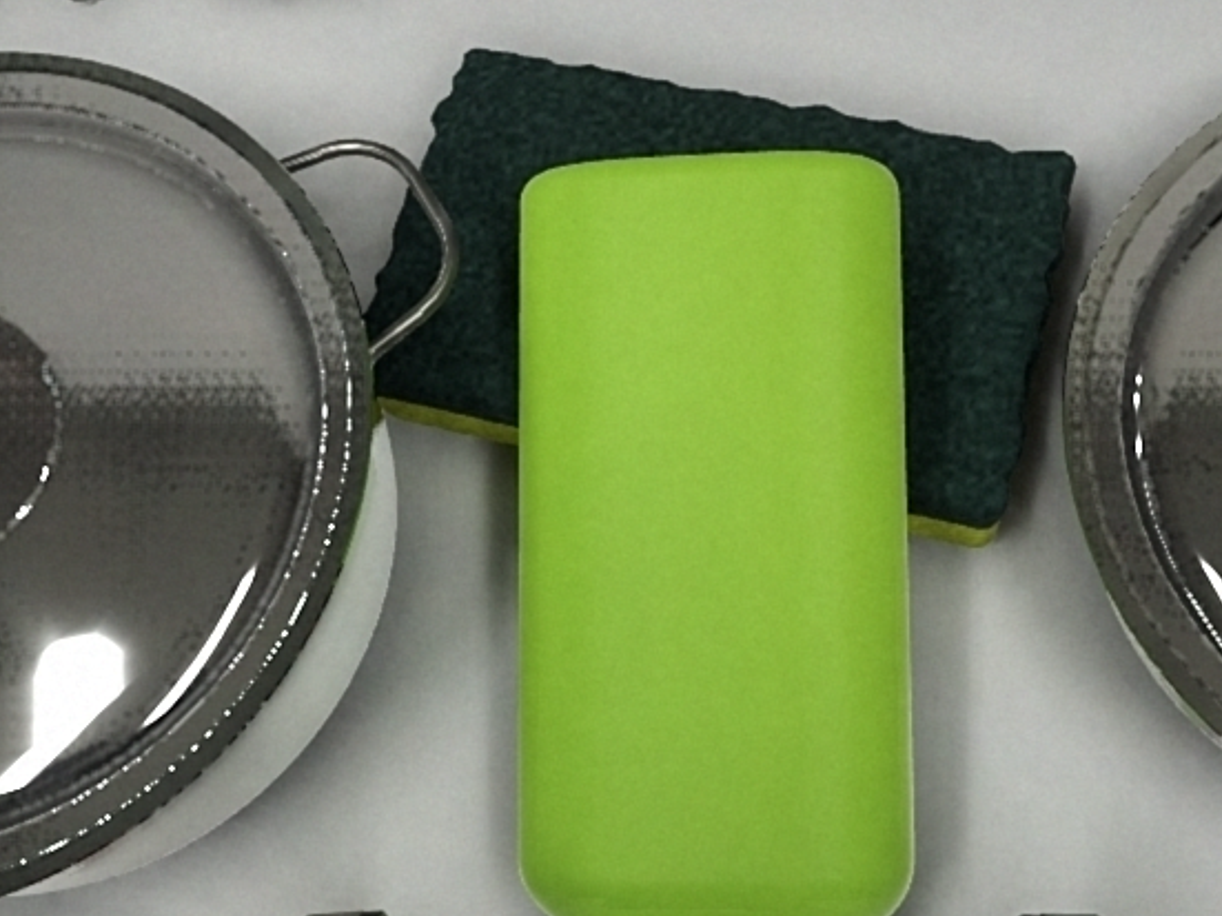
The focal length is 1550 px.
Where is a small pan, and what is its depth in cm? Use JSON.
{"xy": [1196, 706], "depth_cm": 16.5}
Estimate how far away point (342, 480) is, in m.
0.167
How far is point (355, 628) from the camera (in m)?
0.187
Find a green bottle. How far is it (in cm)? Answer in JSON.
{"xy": [708, 367], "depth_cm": 16.2}
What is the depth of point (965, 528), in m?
0.193
